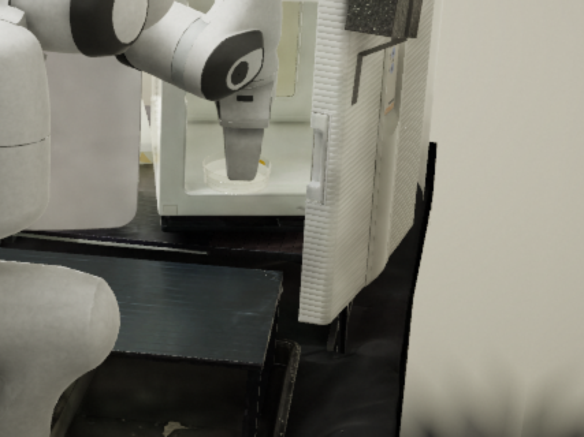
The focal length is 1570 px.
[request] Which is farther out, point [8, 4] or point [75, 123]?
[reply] Point [75, 123] is farther.
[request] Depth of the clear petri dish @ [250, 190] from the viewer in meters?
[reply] The camera is 2.17 m from the clear petri dish @ [250, 190].
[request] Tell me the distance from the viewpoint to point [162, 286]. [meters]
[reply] I'd say 2.10 m.
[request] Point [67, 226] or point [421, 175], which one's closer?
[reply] Point [67, 226] sits closer.
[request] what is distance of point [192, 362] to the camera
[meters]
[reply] 1.93 m or so.
